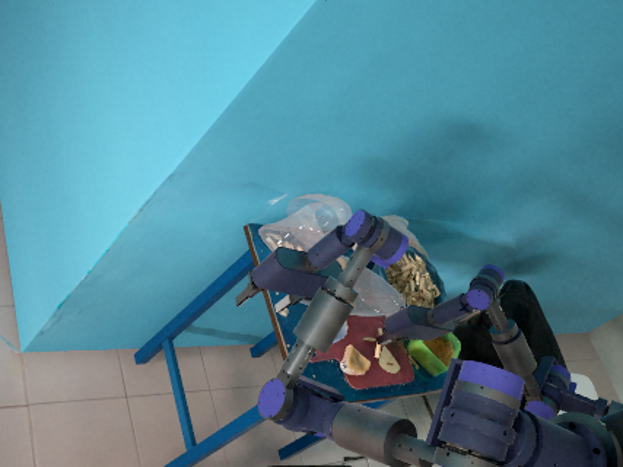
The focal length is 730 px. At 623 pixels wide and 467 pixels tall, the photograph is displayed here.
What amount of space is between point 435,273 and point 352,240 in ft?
2.658

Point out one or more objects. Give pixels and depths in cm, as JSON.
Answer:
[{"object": "green rectangular container", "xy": [432, 364], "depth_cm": 192.0}]

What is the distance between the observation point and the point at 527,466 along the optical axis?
107.1cm

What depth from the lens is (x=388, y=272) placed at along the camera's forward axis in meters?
1.982

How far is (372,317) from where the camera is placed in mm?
1917

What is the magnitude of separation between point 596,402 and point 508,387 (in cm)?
78.6

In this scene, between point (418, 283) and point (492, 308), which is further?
point (418, 283)

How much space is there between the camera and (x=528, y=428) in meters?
1.061

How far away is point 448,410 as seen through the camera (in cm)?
105.0

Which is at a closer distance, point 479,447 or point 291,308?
point 479,447

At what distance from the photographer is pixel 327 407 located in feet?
4.200

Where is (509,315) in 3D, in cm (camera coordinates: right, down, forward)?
(68.1, 28.3, 250.1)

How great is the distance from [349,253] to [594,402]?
2.366 ft

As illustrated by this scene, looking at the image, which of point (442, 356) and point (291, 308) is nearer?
point (291, 308)

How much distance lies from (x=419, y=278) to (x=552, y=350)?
0.676m

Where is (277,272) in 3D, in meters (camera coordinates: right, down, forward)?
(-0.061, 0.071, 1.335)

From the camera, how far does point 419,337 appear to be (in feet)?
5.737

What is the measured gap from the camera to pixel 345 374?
1747 mm
